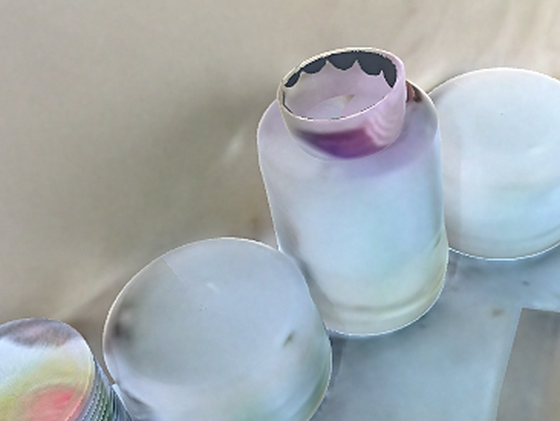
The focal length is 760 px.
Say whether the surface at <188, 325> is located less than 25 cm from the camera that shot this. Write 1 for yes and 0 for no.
0

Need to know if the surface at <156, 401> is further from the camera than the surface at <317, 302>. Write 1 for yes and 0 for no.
0

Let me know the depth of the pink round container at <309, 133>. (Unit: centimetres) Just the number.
54.4

